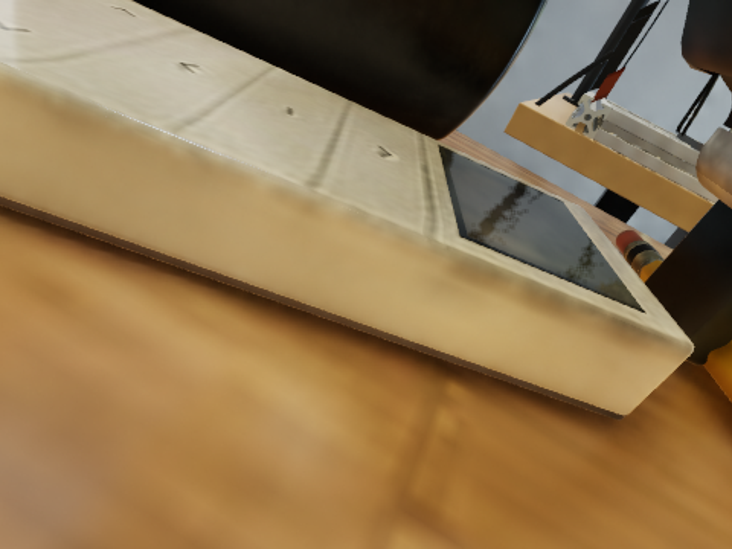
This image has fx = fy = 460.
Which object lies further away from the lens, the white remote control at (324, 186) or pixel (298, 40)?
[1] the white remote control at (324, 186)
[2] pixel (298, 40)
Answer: 2
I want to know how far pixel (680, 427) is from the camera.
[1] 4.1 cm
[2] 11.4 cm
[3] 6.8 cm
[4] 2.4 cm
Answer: 3
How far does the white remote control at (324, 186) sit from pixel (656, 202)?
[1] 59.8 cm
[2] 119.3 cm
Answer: 1
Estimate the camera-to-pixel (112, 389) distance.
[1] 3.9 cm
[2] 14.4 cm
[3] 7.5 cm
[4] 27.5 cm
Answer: 1
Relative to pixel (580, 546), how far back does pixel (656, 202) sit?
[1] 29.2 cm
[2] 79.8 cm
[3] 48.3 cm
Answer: 3
